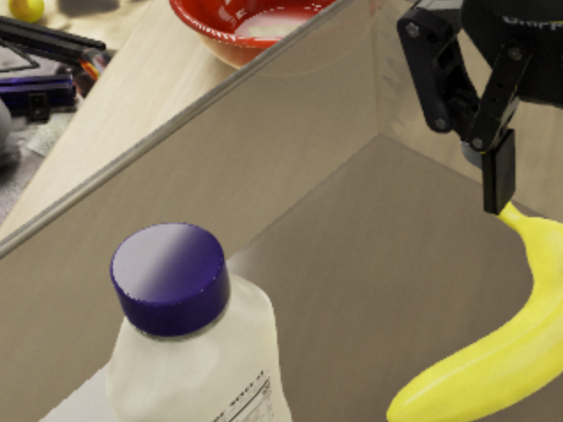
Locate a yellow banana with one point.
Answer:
(555, 346)

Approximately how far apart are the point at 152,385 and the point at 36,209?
297mm

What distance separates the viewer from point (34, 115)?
1.052 m

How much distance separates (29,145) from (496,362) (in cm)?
68.9

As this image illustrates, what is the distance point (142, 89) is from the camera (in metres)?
0.696

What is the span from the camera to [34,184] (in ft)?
2.081

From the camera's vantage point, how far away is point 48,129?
1039 mm

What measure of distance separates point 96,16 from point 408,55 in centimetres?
84.5

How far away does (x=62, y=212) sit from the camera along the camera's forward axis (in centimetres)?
45.0

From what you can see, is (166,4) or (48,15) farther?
(48,15)

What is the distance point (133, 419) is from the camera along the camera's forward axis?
1.164 ft

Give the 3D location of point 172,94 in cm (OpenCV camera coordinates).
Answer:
(-7.7, -8.1, 68.8)

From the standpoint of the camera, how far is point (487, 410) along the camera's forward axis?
1.495ft

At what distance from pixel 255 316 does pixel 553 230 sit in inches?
8.57

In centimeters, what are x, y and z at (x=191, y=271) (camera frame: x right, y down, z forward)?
(-3.1, 2.1, 33.7)

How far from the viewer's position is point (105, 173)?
1.510 ft
